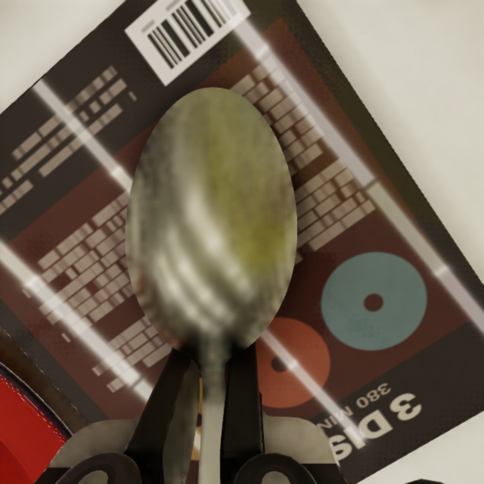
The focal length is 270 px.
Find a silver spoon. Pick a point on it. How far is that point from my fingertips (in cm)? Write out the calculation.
Where the fingertips would meet: pixel (216, 371), depth ~ 8.1 cm
Silver spoon: pixel (205, 222), depth ~ 5.9 cm
Forward = object depth - fingertip depth = 5.9 - 8.1 = -2.2 cm
Right of the fingertips ~ 0.0 cm
Down from the fingertips ~ -4.3 cm
Total distance = sqrt(forward**2 + right**2 + down**2) = sqrt((-2.2)**2 + 0.0**2 + (-4.3)**2) = 4.8 cm
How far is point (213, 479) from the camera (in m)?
0.085
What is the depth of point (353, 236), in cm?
8.4
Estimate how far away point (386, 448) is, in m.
0.096
